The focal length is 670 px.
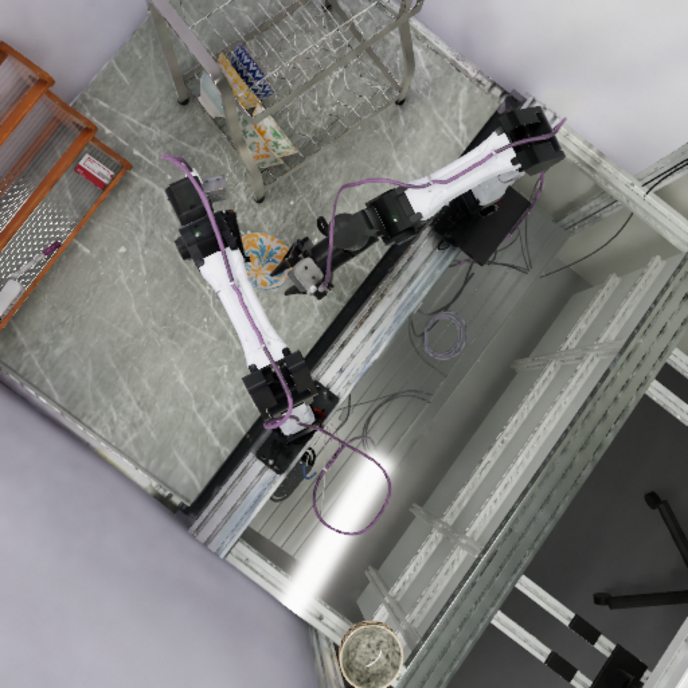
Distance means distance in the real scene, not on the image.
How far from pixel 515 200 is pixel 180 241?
0.811 meters

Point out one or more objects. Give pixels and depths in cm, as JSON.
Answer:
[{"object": "silver metal dish rack", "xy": [161, 11], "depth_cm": 100.2}, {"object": "bowl", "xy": [376, 655], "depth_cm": 131.7}]

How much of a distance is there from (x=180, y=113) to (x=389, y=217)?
23.23 inches

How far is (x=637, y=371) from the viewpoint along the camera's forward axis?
1.481 m

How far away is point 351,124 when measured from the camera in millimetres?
1453

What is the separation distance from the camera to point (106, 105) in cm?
139.7

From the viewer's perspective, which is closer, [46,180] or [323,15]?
[46,180]

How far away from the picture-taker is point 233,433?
1371 mm

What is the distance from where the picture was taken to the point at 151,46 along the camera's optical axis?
4.653ft

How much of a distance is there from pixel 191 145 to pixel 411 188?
572 mm

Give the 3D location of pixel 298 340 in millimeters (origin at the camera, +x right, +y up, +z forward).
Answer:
(-94, 7, 1402)

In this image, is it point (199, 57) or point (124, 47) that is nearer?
point (199, 57)

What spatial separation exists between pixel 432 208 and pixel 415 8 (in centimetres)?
33.8

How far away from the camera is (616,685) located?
1355 millimetres

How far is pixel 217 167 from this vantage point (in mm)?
1413

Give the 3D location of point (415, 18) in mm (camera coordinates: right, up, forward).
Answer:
(162, 733, 1504)

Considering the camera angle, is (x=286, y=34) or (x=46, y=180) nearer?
(x=46, y=180)

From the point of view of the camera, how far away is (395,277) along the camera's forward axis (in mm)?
1445
